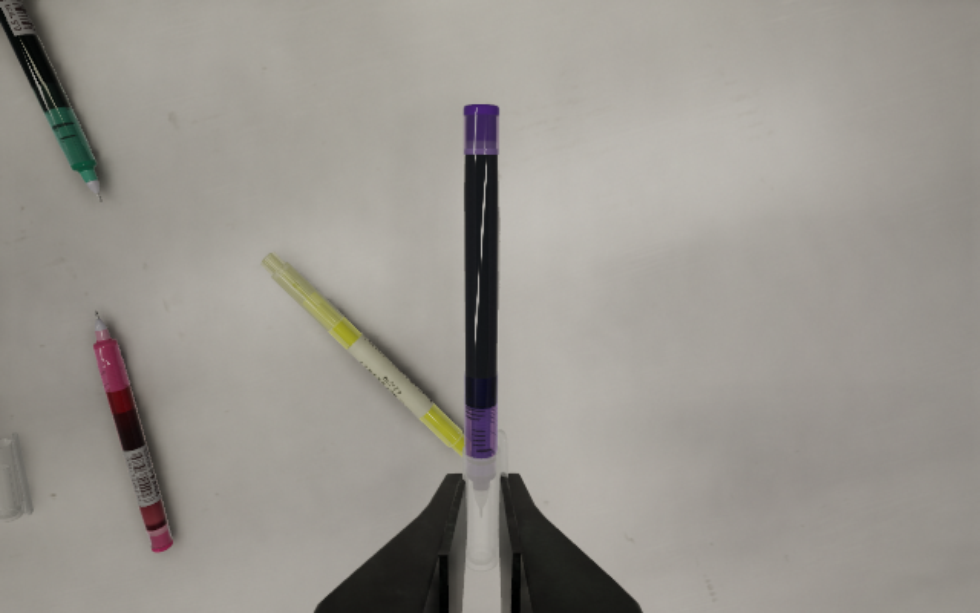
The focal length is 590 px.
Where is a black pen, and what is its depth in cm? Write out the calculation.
Location: (476, 158)
Edges: (481, 104), (481, 458)
Size in pixels = 458 − 104 = 354 px
Physical size ≈ 10.1 cm
Distance = focal length × physical size / size in pixels = 590 × 10.1 / 354 = 16.8 cm
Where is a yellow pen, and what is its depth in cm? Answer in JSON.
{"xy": [401, 393], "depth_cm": 27.5}
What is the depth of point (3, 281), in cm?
27.1
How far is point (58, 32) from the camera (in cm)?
24.4
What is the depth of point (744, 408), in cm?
29.0
